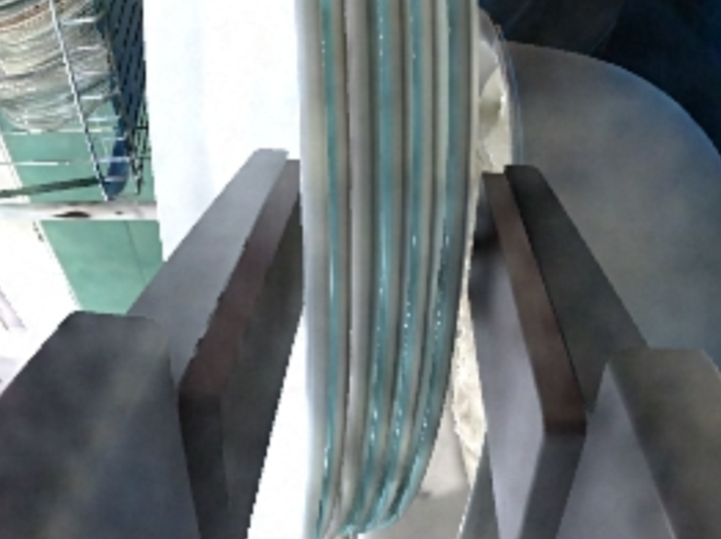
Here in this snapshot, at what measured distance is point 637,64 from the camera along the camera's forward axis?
1.669 ft

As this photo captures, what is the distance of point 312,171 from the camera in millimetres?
64

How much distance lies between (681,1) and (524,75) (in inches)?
6.94

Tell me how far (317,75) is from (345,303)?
2.4 cm

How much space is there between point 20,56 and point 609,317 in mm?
753

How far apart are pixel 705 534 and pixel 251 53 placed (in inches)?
5.80

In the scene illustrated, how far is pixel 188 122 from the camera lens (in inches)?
9.64

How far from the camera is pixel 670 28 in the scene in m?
0.453

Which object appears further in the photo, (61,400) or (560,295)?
(560,295)

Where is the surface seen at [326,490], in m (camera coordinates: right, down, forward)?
(-0.005, 0.030, 0.091)

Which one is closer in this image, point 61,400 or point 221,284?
point 61,400

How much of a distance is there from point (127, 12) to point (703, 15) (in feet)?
1.797

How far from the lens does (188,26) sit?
231 mm

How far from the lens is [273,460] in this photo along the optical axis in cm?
15.6

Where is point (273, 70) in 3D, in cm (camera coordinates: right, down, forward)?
(-1.8, -4.0, 13.7)

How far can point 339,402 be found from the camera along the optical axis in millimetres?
80

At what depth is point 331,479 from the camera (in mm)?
89

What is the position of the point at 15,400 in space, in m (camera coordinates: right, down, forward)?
(-0.018, 0.007, 0.034)

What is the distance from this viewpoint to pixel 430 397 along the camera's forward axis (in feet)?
0.287

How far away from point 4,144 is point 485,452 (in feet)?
3.992
